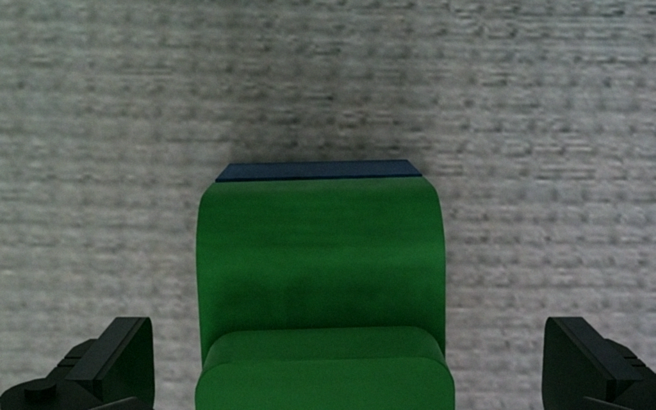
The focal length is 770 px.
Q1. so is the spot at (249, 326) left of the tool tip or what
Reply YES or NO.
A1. YES

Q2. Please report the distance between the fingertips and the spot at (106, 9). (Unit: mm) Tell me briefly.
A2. The spot at (106, 9) lies roughly 152 mm from the fingertips.

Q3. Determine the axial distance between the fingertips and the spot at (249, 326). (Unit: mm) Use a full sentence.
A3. The spot at (249, 326) lies ahead of the gripper tips, along the gripper axis, by 22 mm.

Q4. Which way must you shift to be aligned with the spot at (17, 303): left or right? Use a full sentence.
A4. Horizontally, the spot at (17, 303) is offset from the gripper to the left.

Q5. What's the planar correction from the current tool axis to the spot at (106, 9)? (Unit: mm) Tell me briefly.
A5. Move 79 mm to the left and 82 mm up.

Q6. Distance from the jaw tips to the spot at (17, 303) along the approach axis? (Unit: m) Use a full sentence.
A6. The forward distance from the fingertips along the tool axis to the spot at (17, 303) is 0.101 m.

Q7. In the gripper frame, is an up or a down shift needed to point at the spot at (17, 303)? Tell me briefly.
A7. Shift down.

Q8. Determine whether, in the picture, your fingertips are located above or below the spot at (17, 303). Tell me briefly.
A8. In the picture, the fingertips are below the spot at (17, 303).

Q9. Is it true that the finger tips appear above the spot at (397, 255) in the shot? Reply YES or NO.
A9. NO.

